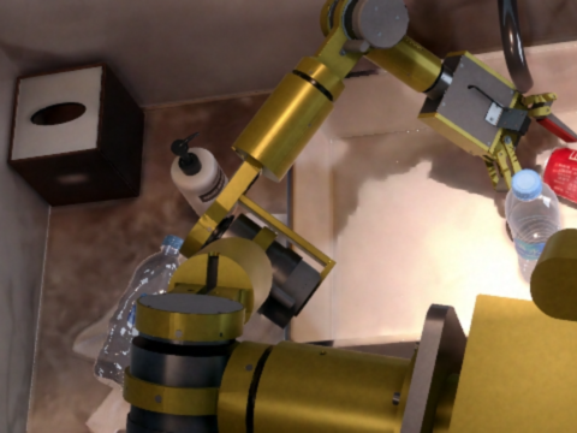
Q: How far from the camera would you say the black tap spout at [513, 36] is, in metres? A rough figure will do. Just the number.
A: 1.6
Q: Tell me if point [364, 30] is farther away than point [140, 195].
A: no
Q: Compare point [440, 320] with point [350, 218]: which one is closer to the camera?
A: point [440, 320]
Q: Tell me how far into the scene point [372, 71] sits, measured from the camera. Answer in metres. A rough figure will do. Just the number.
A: 1.8
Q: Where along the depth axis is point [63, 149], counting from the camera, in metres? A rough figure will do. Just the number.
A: 1.8
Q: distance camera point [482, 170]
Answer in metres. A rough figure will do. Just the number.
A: 1.8
